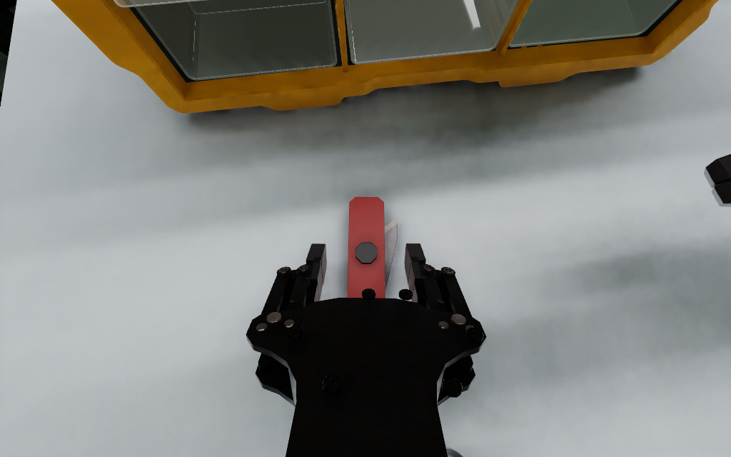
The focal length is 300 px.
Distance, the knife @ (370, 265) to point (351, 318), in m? 0.077 m or so.
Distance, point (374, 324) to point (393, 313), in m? 0.010 m or so.
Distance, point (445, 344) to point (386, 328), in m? 0.022 m or so.
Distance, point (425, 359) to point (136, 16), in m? 0.244 m or so.
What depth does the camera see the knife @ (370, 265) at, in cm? Maybe 19.6 cm.
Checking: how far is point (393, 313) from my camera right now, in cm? Estimated at 12.4 cm.
